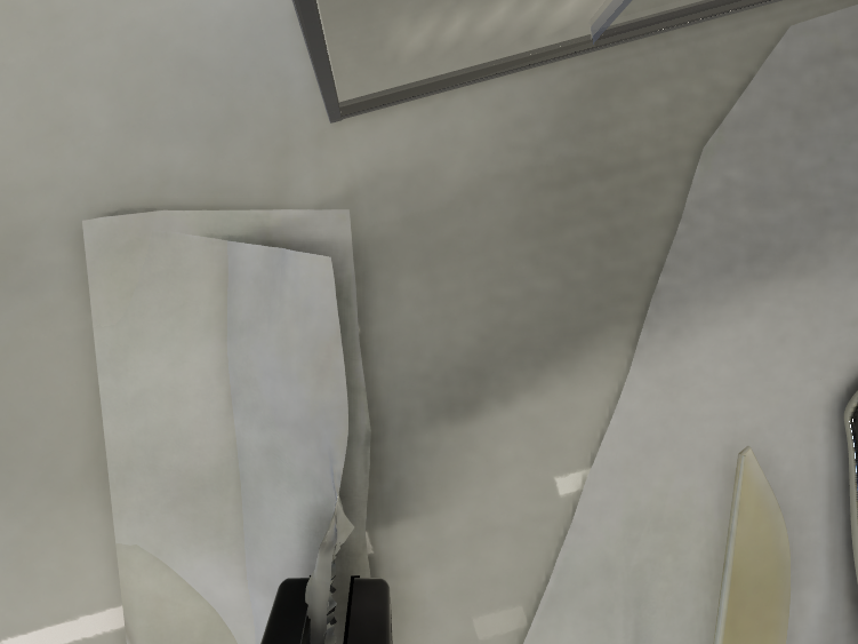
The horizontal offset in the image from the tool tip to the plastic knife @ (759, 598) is 98 millimeters right.
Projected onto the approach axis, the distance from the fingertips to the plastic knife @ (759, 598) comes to 17 millimeters.
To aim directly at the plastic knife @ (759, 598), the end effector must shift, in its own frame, down.
